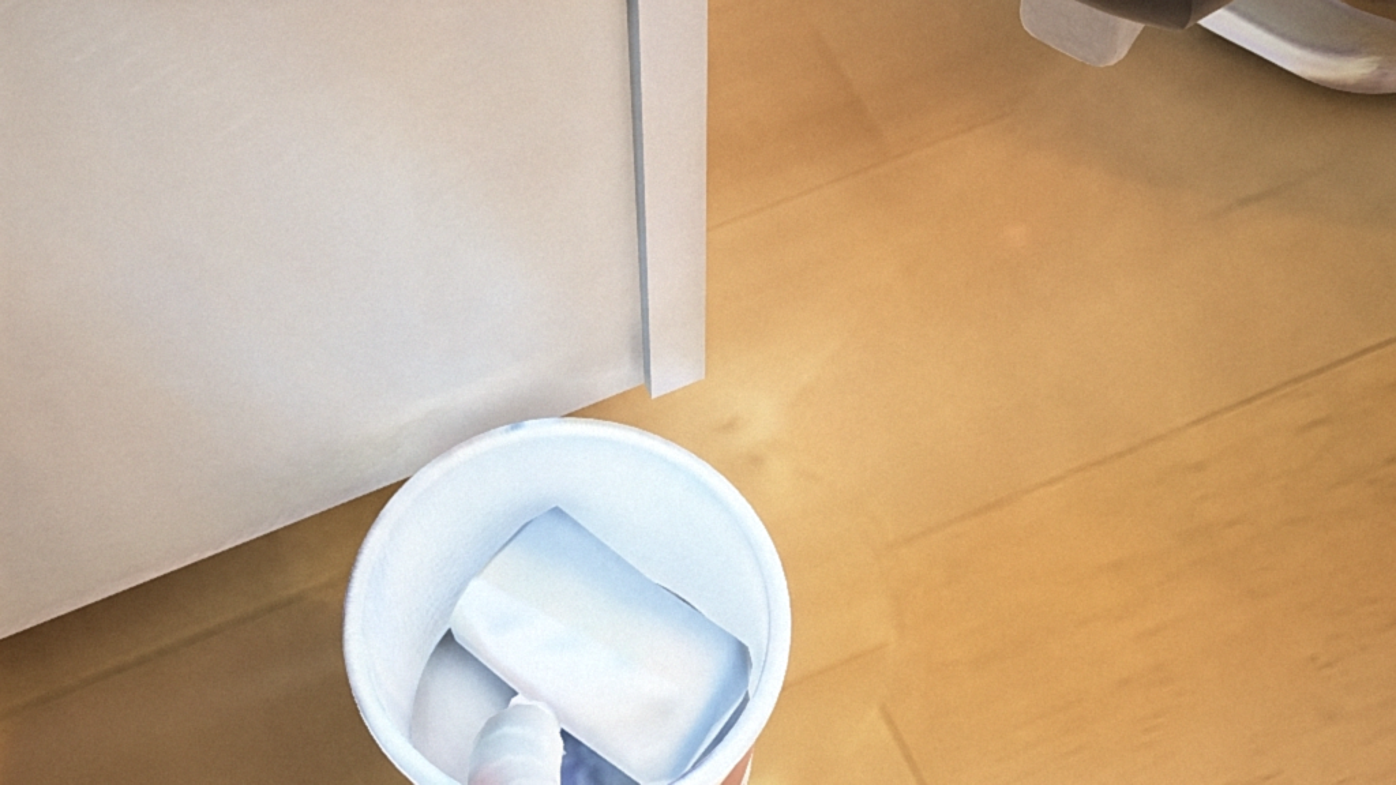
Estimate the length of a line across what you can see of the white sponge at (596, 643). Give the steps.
Actual span ≈ 9.0 cm
Edges: (486, 562), (717, 733)
Span in the image = √((717 - 486)² + (733 - 562)²) = 287 px
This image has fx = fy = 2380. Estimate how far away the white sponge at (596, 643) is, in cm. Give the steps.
Distance = focal length · actual span / span in the image = 2380 · 9.0 / 287 = 74.6 cm
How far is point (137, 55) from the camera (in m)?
0.529
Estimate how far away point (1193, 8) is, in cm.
60.6
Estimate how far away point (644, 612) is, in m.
0.714
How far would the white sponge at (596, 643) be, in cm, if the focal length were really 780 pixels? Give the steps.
Distance = focal length · actual span / span in the image = 780 · 9.0 / 287 = 24.5 cm
